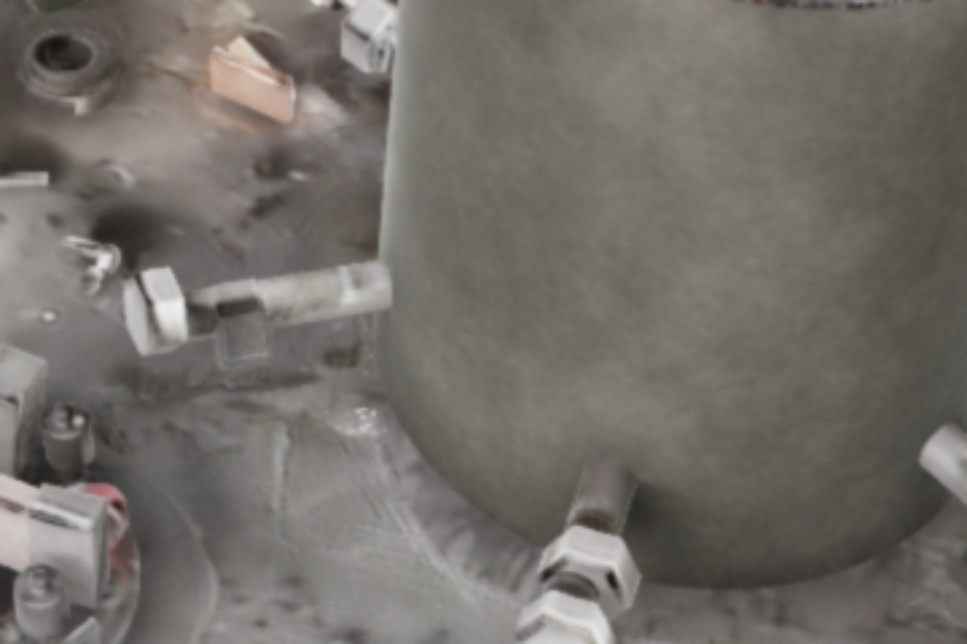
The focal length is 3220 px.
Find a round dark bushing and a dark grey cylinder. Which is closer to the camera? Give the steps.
Round dark bushing: pixel (87, 97), depth ~ 77.3 cm
Dark grey cylinder: pixel (731, 183), depth ~ 59.8 cm
Comparison: 59.8 < 77.3
Closer: dark grey cylinder
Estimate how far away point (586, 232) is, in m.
0.62
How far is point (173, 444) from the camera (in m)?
0.70
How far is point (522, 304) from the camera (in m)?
0.64
